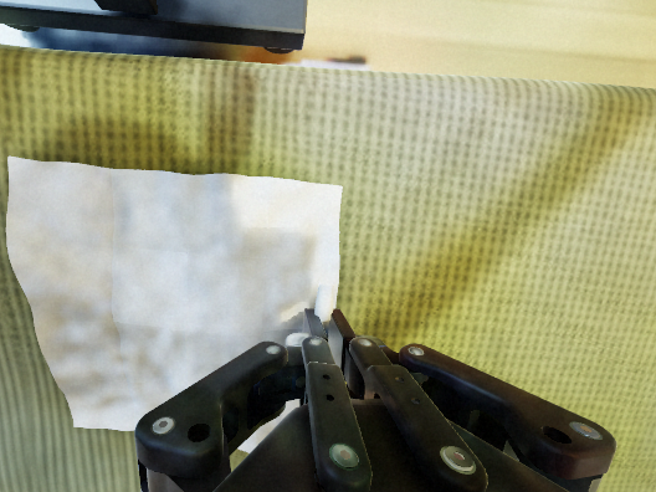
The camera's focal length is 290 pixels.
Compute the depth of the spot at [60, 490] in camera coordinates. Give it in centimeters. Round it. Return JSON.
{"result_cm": 16}
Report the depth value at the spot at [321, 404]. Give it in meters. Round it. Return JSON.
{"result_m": 0.08}
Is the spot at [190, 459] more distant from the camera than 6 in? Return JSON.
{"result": false}
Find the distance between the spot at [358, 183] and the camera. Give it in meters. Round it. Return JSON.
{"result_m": 0.17}
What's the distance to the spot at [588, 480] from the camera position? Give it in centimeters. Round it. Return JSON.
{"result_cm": 8}
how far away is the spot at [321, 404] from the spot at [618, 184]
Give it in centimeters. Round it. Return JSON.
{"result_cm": 23}
